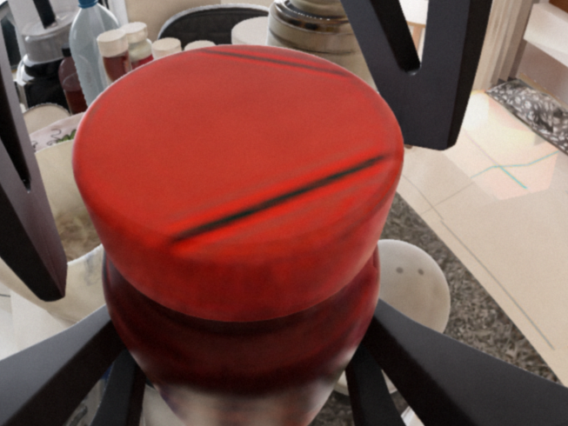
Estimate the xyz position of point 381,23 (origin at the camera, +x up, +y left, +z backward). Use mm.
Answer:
(38, -20, -76)

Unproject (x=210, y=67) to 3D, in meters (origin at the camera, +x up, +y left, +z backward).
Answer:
(0.024, 0.012, -0.064)

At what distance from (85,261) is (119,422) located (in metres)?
0.284

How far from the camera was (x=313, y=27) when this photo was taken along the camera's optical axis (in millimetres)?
210

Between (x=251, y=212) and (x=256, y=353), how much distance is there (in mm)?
27

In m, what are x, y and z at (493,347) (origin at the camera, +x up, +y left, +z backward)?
(-0.130, -0.198, -0.346)

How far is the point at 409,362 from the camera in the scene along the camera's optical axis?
0.066 metres

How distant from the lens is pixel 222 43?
1.797 feet

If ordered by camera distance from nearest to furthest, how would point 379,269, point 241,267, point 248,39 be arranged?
point 241,267
point 379,269
point 248,39

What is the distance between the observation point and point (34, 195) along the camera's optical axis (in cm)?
5.2

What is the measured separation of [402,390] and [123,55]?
52.9 cm

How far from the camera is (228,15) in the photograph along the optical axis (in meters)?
0.528

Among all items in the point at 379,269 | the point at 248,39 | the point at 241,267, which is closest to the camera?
the point at 241,267

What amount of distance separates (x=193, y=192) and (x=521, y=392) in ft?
0.171

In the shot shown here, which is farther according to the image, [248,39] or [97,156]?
[248,39]

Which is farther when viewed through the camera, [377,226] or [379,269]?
[379,269]

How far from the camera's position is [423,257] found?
0.283 meters

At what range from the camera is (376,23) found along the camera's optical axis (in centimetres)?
7.7

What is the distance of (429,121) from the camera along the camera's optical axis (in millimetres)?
74

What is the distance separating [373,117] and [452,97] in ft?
0.068

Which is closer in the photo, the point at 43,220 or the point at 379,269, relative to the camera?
the point at 43,220

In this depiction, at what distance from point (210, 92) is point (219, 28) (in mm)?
540

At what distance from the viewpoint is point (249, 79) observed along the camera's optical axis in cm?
6.2
